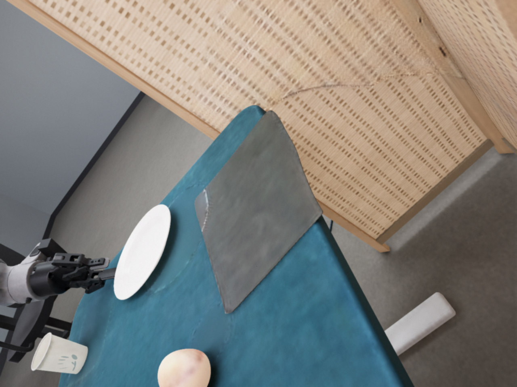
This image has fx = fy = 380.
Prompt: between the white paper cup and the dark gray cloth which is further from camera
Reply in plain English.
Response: Out of the white paper cup and the dark gray cloth, the one further from the camera is the white paper cup.

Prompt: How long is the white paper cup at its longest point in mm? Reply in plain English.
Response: The longest side of the white paper cup is approximately 102 millimetres.

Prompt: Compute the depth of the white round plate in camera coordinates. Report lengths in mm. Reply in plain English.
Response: The white round plate has a depth from the camera of 808 millimetres.

